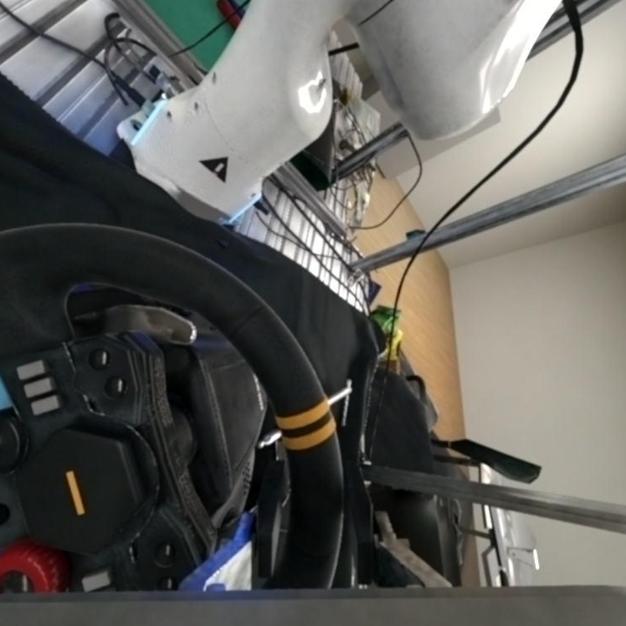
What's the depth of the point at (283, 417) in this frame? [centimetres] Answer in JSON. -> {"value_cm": 13.0}
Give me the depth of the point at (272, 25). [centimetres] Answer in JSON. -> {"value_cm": 20.7}
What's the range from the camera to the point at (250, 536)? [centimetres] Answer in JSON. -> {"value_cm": 10.3}
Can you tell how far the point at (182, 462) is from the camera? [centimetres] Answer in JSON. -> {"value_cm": 16.3}
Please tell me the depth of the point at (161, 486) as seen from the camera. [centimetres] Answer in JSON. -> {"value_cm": 15.0}
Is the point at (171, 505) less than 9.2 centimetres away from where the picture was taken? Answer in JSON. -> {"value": false}
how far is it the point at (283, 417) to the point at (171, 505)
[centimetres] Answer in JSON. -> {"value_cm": 8.8}
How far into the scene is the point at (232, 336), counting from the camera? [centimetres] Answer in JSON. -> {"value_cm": 13.1}
